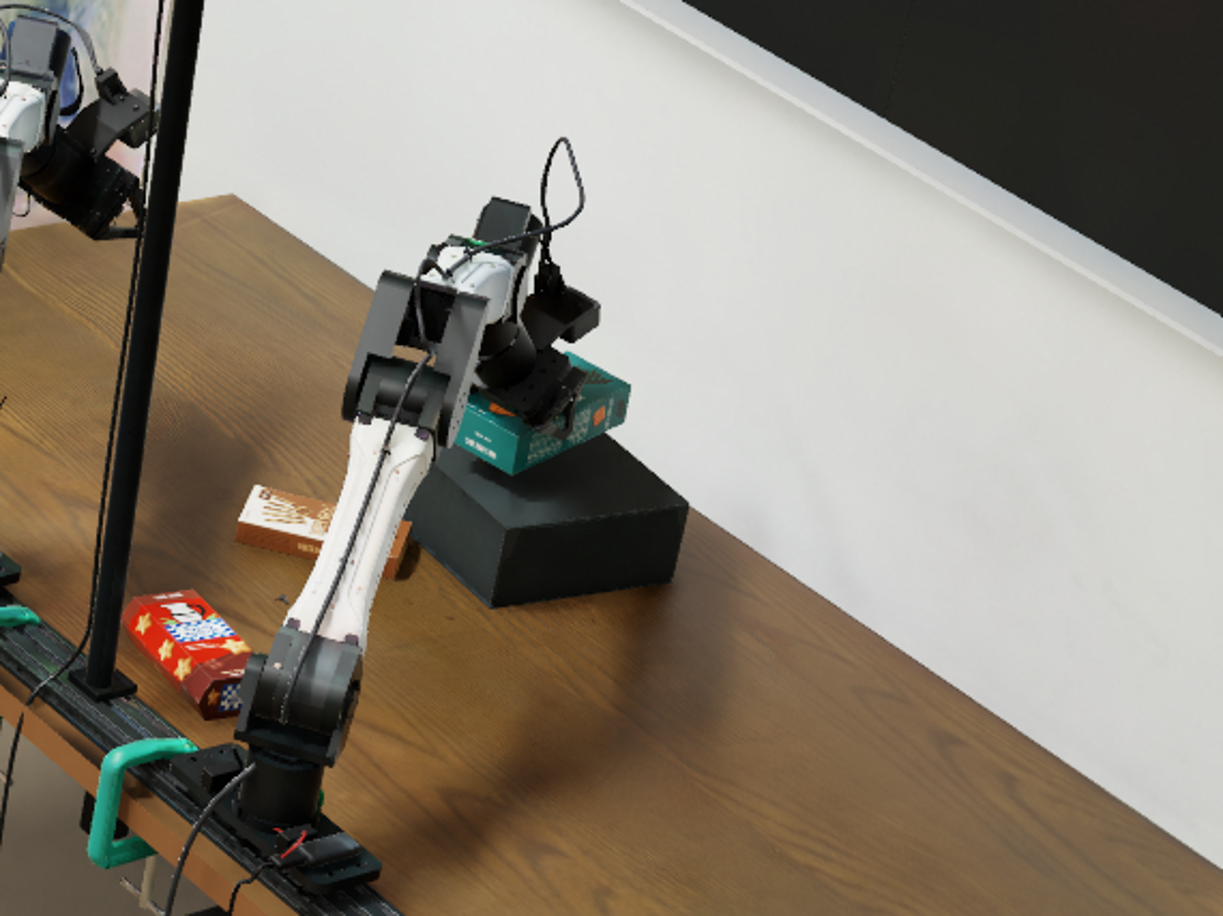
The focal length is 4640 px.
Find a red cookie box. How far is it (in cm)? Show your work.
Position in the image: (172, 625)
Edges: (163, 677), (223, 621)
Size in the image = √((223 − 163)² + (677 − 621)²) = 82 px
Actual size ≈ 7.3 cm
Distance = focal length × actual size ÷ size in the image = 4640 × 7.3 ÷ 82 = 413.1 cm
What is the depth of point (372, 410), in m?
3.716
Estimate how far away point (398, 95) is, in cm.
473.5
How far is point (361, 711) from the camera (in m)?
3.925
